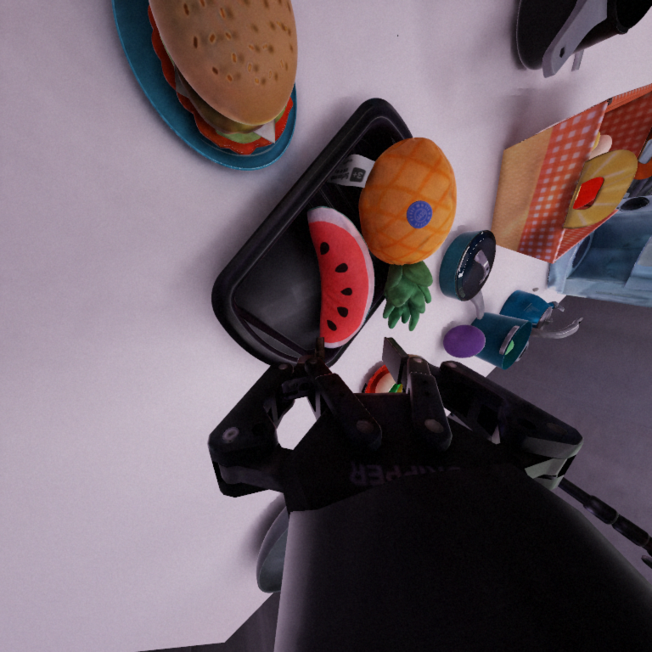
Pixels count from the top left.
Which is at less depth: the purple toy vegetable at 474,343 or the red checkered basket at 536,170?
Should be the red checkered basket.
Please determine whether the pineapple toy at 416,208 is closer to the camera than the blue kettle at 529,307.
Yes.
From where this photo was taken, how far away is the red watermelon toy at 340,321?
19.5 centimeters.
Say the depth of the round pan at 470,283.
32.0 centimeters, roughly.
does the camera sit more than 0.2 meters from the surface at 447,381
No.
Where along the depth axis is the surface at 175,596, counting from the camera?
Roughly 27.4 centimeters.
